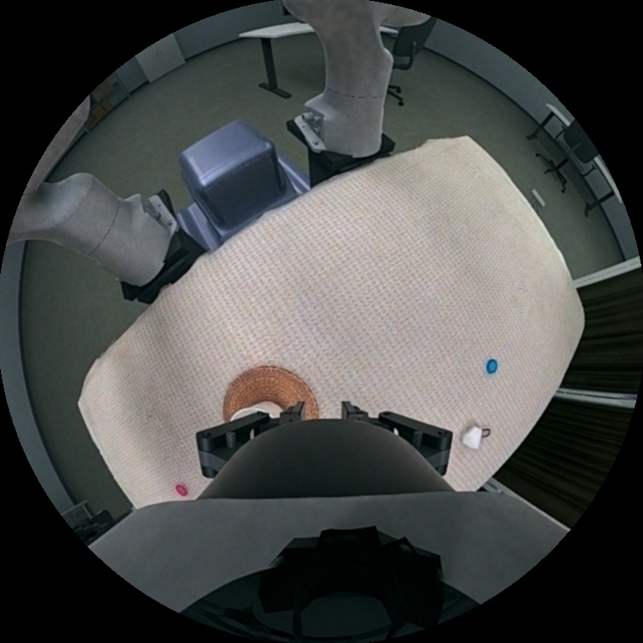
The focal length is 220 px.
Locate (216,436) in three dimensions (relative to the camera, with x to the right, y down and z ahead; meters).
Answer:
(-0.052, 0.057, 0.093)

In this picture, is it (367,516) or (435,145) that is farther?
(435,145)

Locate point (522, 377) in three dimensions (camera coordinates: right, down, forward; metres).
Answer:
(0.431, 0.119, 0.331)

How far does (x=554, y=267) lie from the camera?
1.198ft

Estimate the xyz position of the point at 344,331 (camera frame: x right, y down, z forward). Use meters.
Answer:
(0.036, 0.015, 0.344)

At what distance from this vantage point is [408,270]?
35.7cm

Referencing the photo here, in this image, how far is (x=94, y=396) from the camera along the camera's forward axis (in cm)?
32.3

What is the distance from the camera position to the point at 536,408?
1.052 ft

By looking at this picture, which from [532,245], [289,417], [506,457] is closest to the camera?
[289,417]

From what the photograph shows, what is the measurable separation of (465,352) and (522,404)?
0.722 feet

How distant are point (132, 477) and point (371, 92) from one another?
3.001ft

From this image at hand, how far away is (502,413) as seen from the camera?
0.323 m

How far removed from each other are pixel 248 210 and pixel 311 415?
0.511 metres

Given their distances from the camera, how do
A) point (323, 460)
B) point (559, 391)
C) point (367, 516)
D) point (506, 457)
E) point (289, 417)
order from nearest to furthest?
1. point (367, 516)
2. point (323, 460)
3. point (289, 417)
4. point (506, 457)
5. point (559, 391)

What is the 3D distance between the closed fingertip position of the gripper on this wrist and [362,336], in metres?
0.183

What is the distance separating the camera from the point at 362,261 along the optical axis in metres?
0.359

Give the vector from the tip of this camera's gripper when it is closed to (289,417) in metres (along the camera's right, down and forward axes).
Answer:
(-0.020, -0.024, -0.060)

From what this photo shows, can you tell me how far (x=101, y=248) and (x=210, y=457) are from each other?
35.0 centimetres

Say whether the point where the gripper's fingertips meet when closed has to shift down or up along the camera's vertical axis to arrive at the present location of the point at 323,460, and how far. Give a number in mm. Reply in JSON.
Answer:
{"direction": "up", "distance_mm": 54}

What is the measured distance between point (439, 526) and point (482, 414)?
0.461m

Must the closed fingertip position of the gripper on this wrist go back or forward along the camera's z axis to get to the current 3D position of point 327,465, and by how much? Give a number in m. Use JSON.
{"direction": "back", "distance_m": 0.146}

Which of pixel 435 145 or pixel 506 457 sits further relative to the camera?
pixel 435 145

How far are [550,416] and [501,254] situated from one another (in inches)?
34.60

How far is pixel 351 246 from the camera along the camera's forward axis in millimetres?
362

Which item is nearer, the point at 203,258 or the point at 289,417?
the point at 289,417

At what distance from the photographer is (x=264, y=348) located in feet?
1.117

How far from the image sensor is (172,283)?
393mm
